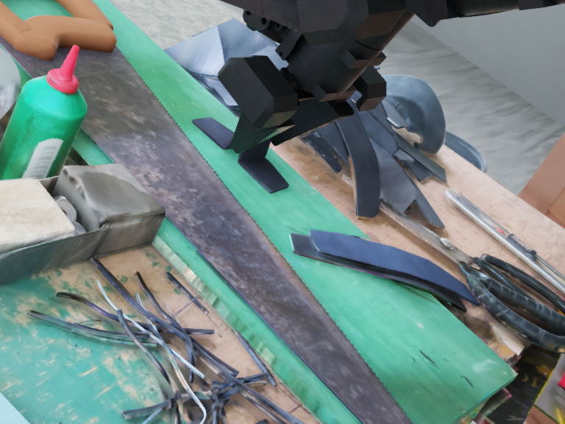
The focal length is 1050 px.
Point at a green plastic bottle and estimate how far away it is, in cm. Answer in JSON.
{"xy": [22, 143], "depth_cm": 80.5}
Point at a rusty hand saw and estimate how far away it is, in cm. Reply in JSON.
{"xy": [256, 268], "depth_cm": 81.6}
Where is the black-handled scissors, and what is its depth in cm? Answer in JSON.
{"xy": [522, 302], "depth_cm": 95.1}
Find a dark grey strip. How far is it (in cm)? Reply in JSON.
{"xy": [361, 146], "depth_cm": 101.0}
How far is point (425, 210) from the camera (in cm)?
103.0
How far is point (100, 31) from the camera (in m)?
1.01
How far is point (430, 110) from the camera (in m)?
1.17
